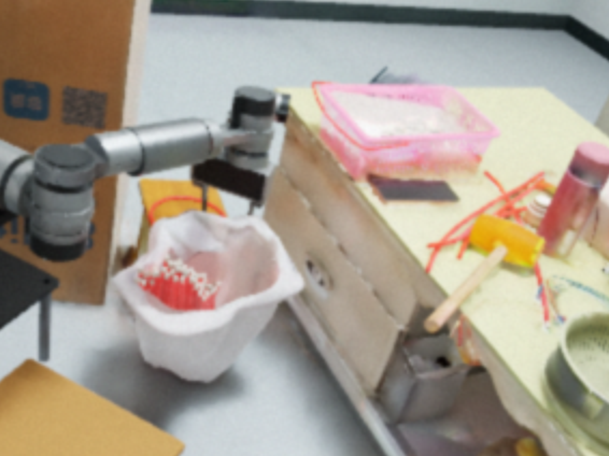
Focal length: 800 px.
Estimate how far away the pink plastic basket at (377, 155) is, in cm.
156.7
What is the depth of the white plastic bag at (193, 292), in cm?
159.6
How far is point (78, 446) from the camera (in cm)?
117.7
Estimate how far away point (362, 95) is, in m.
1.61
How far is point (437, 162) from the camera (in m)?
1.57
